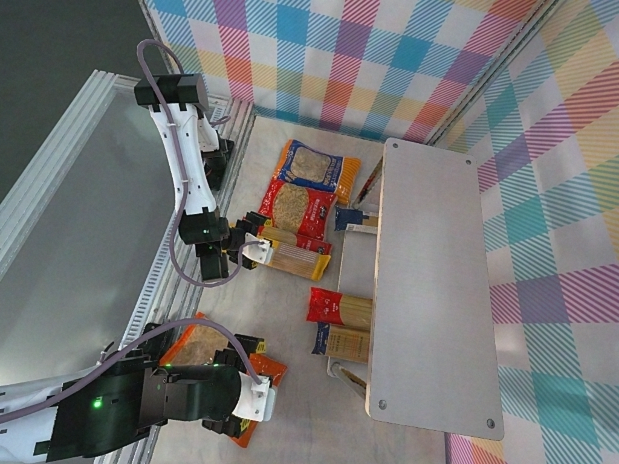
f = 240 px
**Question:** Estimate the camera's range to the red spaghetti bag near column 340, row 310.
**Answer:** approximately 62.5 centimeters

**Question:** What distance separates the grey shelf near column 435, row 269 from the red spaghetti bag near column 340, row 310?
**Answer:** approximately 28.2 centimeters

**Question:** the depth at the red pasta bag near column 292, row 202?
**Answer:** approximately 78.0 centimeters

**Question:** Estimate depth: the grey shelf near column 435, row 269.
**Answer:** approximately 42.2 centimeters

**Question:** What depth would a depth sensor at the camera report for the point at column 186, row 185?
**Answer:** approximately 41.6 centimeters

